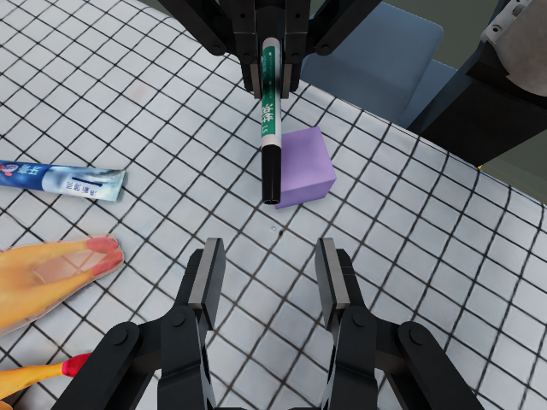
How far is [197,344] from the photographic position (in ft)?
0.28

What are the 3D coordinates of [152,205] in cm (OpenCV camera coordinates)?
(-16.5, 0.1, 35.3)

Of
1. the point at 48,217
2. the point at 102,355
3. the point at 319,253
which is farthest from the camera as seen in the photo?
the point at 48,217

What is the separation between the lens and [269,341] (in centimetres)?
30.7

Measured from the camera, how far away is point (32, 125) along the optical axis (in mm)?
388

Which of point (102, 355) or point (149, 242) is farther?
point (149, 242)

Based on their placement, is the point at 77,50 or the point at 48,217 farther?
the point at 77,50

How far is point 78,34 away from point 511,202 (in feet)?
2.37

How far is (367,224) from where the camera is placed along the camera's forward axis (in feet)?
1.14

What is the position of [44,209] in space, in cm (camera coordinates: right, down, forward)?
(-31.0, 0.6, 35.1)

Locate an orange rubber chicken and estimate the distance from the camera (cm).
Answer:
(44, 285), 27.4 cm

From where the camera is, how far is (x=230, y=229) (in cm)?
34.4

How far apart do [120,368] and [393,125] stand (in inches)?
16.80

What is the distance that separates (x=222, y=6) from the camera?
54.3cm

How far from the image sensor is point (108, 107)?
397mm

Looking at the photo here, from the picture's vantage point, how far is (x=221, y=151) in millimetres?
377

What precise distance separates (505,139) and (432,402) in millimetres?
569

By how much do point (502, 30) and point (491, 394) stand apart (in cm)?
51.2
